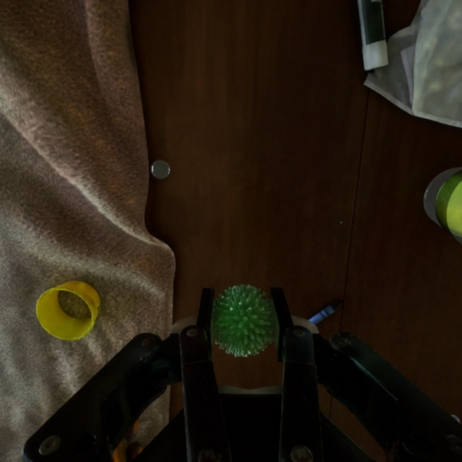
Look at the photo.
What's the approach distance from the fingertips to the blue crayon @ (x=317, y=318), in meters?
0.125 meters
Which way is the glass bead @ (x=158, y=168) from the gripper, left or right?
left
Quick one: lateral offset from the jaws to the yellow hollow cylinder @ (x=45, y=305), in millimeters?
left 200 millimeters
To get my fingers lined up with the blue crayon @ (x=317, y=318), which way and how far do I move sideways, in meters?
right 0.088 meters
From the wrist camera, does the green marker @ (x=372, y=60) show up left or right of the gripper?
right
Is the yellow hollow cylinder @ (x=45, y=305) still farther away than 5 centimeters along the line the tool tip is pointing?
yes
